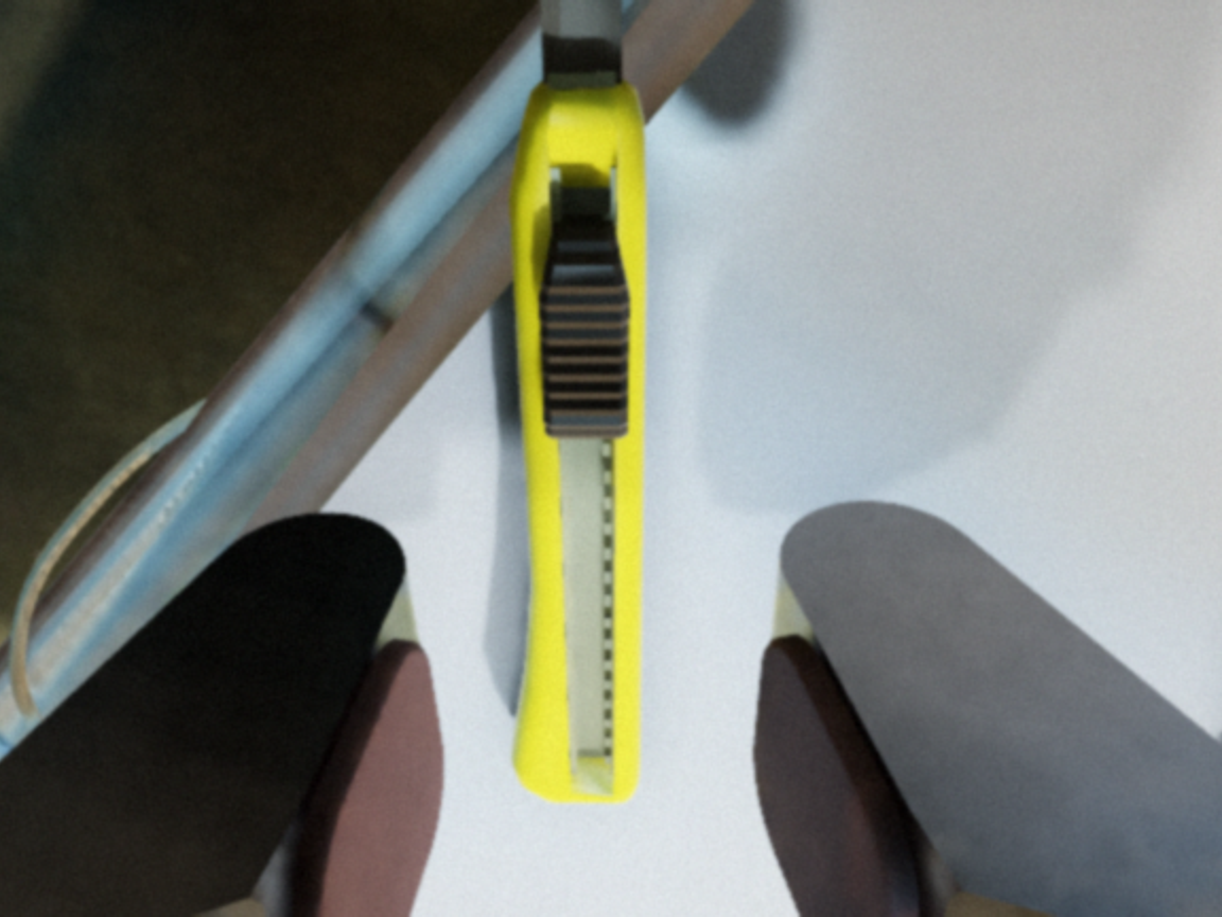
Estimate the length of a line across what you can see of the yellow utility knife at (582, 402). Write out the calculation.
Real size: about 1.5 cm
Edge pixels: (520, 402), (644, 402)
Apparent size = 644 - 520 = 124 px
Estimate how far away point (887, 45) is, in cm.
11.6
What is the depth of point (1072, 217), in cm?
12.8
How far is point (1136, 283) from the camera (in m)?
0.13
